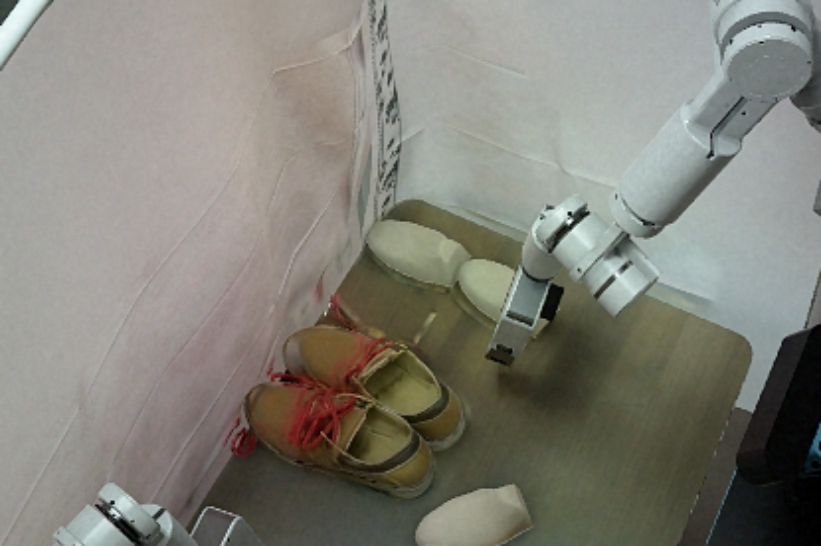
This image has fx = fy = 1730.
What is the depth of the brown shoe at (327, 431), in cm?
234.8
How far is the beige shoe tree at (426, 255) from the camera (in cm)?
251.5
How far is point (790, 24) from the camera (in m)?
1.620
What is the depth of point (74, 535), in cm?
155.4
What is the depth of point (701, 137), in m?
1.683
